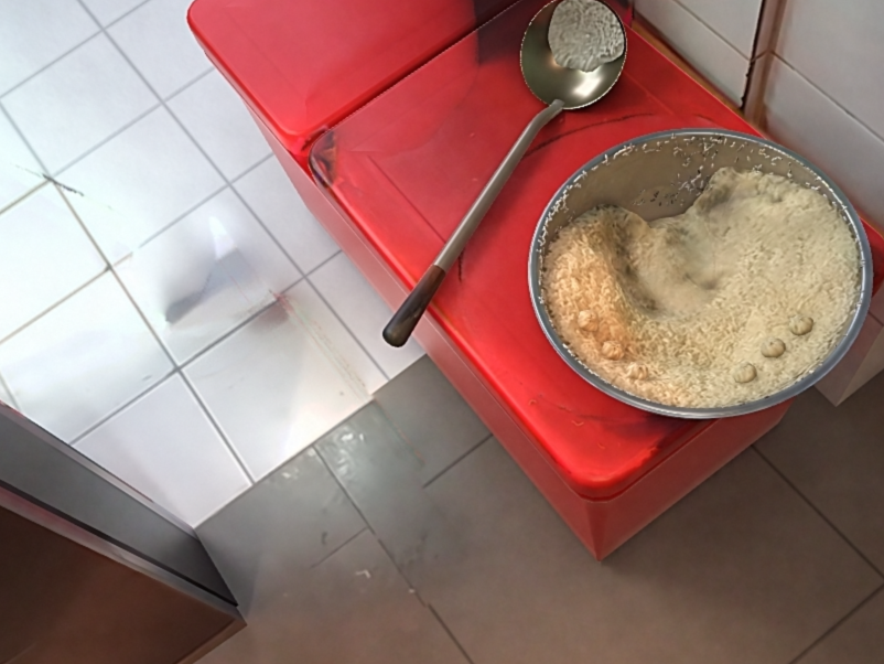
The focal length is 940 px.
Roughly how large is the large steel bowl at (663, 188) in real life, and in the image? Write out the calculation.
Physical size ≈ 35.7 cm
Opposite edges: (527, 273), (872, 273)
Apparent size = 872 - 527 = 345 px
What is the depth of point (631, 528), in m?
1.491
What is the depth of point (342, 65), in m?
1.366
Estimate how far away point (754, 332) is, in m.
1.031
